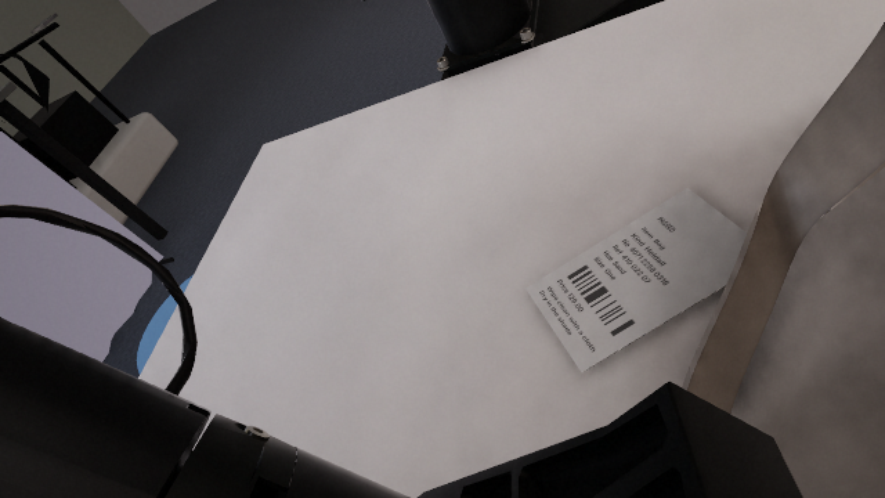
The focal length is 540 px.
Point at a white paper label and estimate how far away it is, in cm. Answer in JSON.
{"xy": [678, 256], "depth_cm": 23.4}
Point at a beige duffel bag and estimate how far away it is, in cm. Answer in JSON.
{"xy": [805, 187], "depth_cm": 18.2}
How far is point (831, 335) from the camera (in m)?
0.190
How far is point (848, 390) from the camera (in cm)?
17.7
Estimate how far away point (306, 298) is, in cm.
33.9
